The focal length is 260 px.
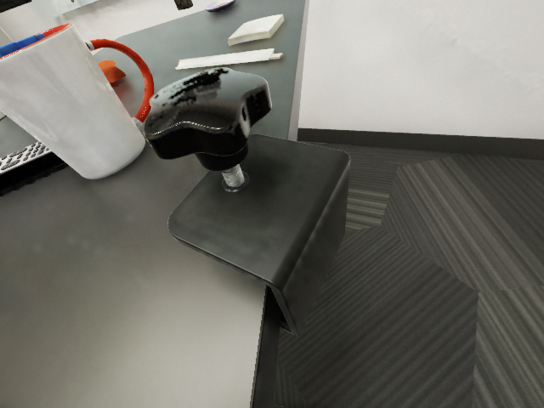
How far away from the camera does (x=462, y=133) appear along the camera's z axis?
1.129 m

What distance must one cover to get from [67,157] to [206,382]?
23.3 centimetres

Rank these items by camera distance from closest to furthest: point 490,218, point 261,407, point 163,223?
1. point 261,407
2. point 163,223
3. point 490,218

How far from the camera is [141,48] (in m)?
0.615

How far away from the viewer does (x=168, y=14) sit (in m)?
1.339

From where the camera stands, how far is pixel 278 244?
105mm

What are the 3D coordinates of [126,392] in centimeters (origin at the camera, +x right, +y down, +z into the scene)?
(-6.8, 8.8, 12.2)

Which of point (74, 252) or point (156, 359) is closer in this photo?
point (156, 359)

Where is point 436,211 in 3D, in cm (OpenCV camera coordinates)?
(66.3, 2.9, 105.0)

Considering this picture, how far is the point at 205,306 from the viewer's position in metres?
0.140

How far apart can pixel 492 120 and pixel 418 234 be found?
550 millimetres

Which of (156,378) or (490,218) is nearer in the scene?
(156,378)

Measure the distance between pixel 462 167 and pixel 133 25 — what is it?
1.889 meters

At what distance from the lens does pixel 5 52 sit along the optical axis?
0.189 metres

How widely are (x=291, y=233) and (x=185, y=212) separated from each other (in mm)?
54

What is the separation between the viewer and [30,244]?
0.219 m

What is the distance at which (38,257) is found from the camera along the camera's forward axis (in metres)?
0.205
